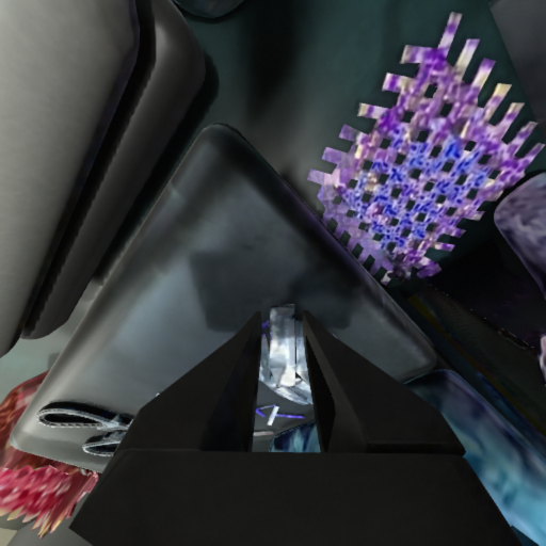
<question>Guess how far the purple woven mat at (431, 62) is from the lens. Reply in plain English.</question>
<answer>From the lens, the purple woven mat at (431, 62) is about 8 inches away.</answer>
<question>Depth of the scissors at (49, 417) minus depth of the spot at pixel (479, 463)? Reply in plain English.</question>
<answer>Taking the spot at pixel (479, 463) as the reference, the scissors at (49, 417) are farther away by 4 inches.</answer>
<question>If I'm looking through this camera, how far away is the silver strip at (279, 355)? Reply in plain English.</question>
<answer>Looking through the camera, the silver strip at (279, 355) is about 6 inches away.</answer>
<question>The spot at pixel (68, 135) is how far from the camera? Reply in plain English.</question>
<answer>Judging by eye, the spot at pixel (68, 135) is 5 inches from the camera.</answer>
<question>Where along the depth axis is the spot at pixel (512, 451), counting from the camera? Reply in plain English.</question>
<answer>Judging by eye, the spot at pixel (512, 451) is 4 inches from the camera.</answer>
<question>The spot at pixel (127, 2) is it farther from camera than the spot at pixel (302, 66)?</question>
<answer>No.</answer>
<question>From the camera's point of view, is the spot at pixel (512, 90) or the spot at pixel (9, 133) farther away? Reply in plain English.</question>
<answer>Between the spot at pixel (9, 133) and the spot at pixel (512, 90), the greater distance from the camera belongs to the spot at pixel (512, 90).</answer>
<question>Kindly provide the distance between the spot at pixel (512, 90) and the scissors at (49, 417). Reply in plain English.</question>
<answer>The distance of the spot at pixel (512, 90) from the scissors at (49, 417) is about 26 inches.</answer>
